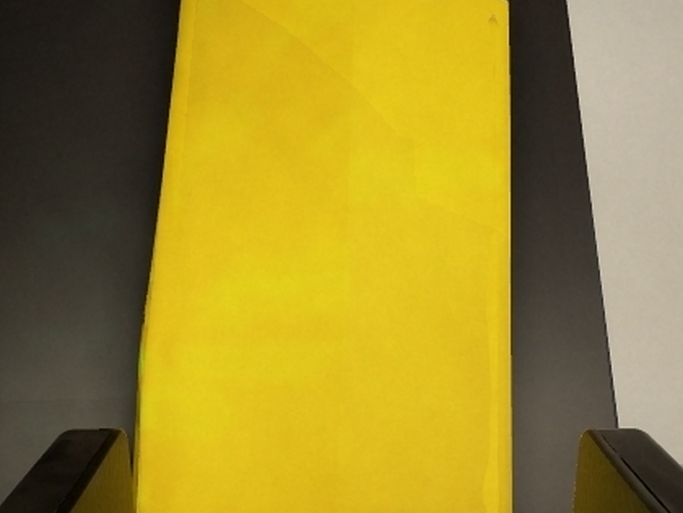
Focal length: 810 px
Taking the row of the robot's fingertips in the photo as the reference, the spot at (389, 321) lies above it.
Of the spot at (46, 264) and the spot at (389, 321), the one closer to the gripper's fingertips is the spot at (389, 321).
